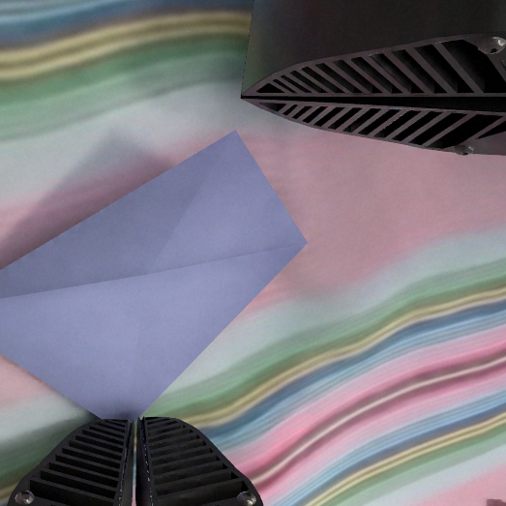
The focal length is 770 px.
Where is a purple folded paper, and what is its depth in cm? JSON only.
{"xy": [201, 226], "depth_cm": 17.0}
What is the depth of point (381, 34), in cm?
11.9
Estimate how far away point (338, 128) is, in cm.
15.3
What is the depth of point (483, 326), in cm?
26.9
